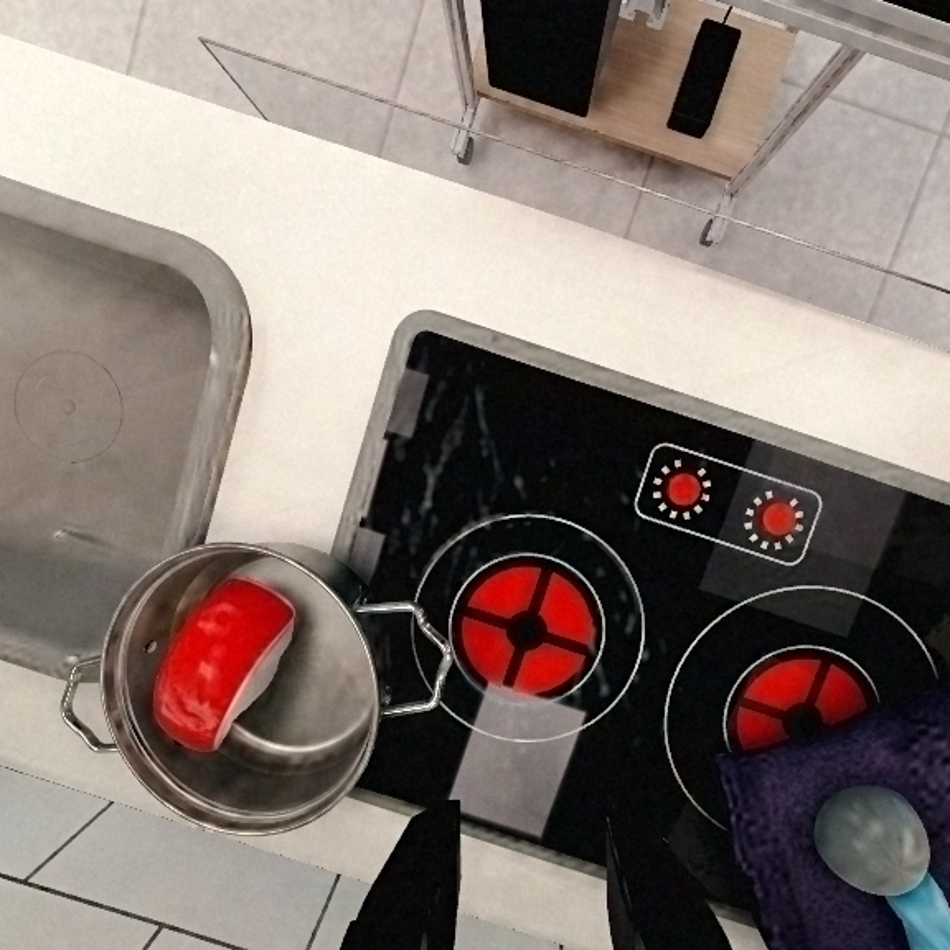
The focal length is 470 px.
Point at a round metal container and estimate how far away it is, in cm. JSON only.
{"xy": [338, 647], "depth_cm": 18.0}
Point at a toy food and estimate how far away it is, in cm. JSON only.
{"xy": [205, 675], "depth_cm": 15.2}
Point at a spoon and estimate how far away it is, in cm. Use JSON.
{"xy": [870, 843], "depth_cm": 16.0}
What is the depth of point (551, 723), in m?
0.185
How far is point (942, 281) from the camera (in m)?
0.821
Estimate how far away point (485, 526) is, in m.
0.179
